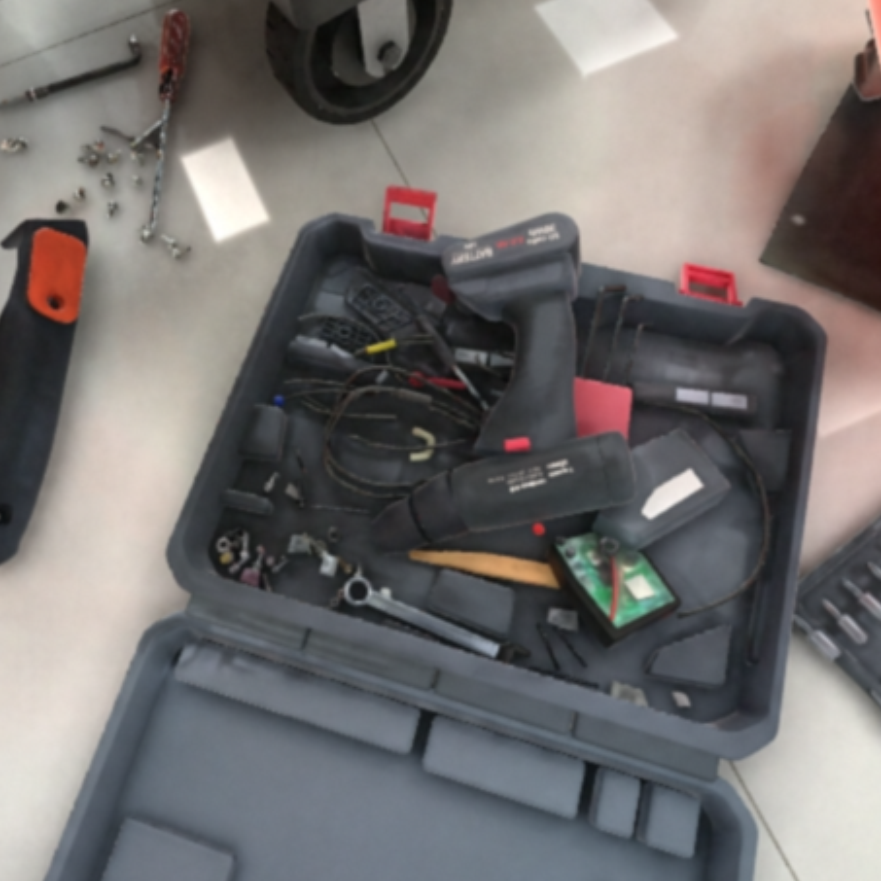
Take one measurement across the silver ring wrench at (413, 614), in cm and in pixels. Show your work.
Actual span ~ 12.6 cm
Edges: (345, 585), (511, 656)
Apparent span = sqrt((511 - 345)**2 + (656 - 585)**2) = 181 px
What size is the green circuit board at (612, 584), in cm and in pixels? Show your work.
Actual span ~ 7.6 cm
Edges: (575, 535), (646, 629)
Apparent span = sqrt((646 - 575)**2 + (629 - 535)**2) = 118 px
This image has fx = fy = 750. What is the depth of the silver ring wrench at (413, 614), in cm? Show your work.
Depth = focal length * actual span / apparent span = 750 * 12.6 / 181 = 52.2 cm
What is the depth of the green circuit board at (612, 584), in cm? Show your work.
Depth = focal length * actual span / apparent span = 750 * 7.6 / 118 = 48.3 cm
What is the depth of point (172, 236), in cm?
68.6
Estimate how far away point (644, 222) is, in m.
0.649
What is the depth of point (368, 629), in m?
0.495
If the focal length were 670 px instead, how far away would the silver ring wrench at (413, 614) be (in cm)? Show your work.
Depth = focal length * actual span / apparent span = 670 * 12.6 / 181 = 46.6 cm
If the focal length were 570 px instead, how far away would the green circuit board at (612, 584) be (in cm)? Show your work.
Depth = focal length * actual span / apparent span = 570 * 7.6 / 118 = 36.7 cm
